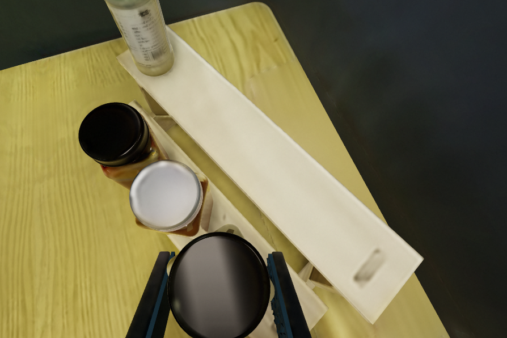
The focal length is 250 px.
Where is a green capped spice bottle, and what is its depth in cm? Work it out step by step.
Location: (146, 33)
Edges: (120, 33), (164, 21)
Size in the image = √((164 − 120)² + (33 − 21)²) = 46 px
True size ≈ 3.3 cm
Depth = focal length × true size / size in the image = 250 × 3.3 / 46 = 17.9 cm
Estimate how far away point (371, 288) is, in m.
0.167
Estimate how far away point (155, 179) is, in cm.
15.0
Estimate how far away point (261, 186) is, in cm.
18.9
